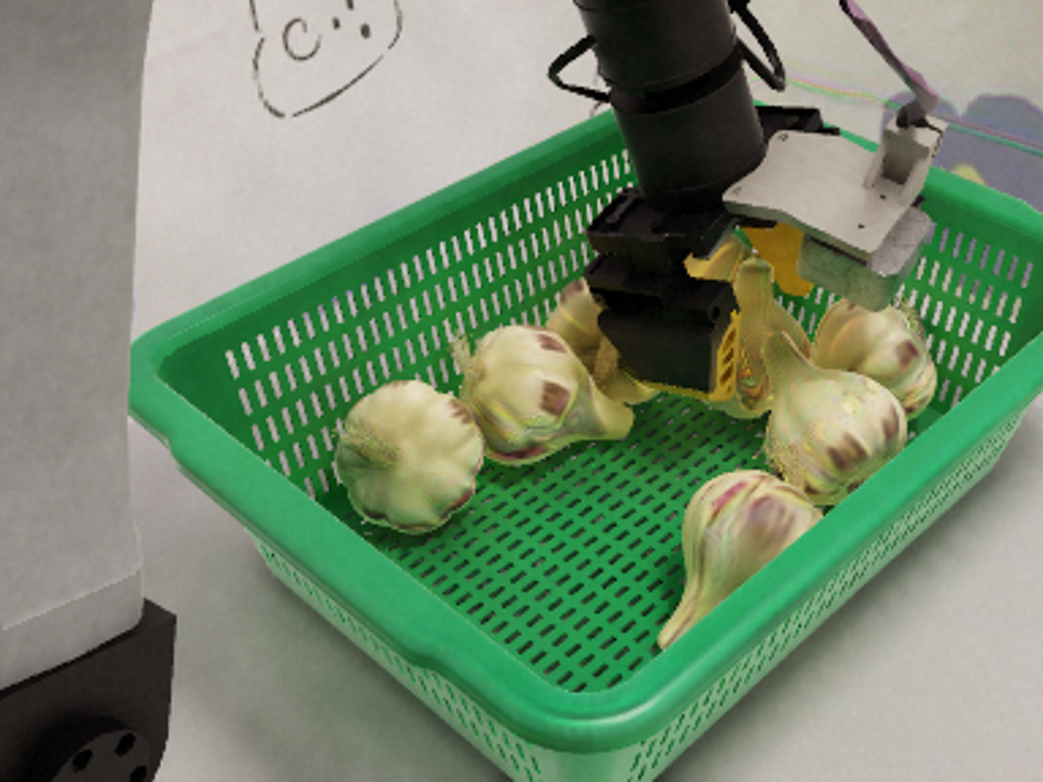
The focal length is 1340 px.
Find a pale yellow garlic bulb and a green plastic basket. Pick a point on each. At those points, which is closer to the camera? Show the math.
Pale yellow garlic bulb: pixel (430, 462), depth ≈ 54.9 cm
Green plastic basket: pixel (267, 500), depth ≈ 44.3 cm
Comparison: 44.3 < 54.9
Answer: green plastic basket
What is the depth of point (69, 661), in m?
0.329
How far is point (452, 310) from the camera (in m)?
0.615
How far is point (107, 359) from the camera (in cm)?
31.9
